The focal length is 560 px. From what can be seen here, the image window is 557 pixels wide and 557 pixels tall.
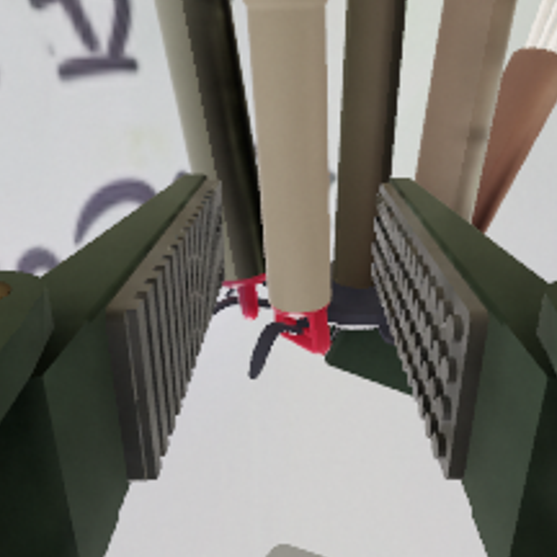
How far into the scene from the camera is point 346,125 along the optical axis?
181mm

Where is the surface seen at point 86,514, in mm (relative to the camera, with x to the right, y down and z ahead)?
(-17, 21, 51)

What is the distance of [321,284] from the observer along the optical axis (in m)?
0.176

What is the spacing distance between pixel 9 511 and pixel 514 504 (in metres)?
0.043

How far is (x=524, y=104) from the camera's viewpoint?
0.595 feet

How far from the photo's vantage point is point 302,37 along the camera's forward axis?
14.4cm

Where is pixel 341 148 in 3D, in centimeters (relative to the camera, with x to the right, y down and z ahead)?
(2.2, -4.3, 18.5)

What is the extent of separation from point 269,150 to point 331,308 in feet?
0.184

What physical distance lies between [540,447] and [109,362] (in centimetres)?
4.1

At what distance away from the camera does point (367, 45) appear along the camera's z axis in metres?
0.169

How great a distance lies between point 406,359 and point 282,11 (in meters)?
0.100

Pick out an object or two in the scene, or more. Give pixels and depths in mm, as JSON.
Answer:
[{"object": "white wire whisk", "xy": [529, 83], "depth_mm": 180}, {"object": "dark grey handled whisk", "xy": [205, 83], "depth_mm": 170}, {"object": "beige handled whisk", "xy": [284, 109], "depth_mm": 151}]

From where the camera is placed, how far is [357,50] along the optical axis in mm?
171

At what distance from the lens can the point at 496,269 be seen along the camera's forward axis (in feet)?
0.210

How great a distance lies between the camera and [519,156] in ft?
0.611
